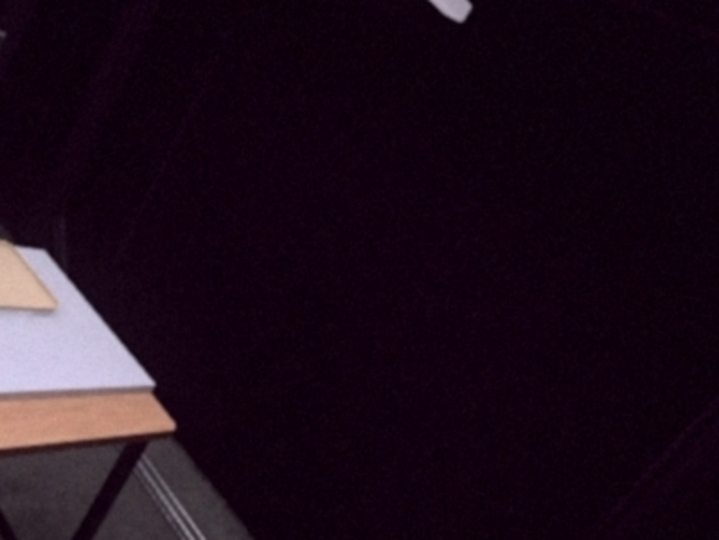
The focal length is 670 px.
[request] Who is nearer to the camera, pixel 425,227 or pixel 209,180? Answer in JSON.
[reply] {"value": "pixel 425,227"}
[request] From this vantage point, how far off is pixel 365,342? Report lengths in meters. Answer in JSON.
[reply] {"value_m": 2.03}
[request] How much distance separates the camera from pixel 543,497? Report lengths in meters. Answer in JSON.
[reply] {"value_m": 1.77}
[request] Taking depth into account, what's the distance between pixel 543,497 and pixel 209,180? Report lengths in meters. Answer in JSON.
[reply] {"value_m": 1.48}
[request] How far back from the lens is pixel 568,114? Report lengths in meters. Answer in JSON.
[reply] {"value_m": 1.81}
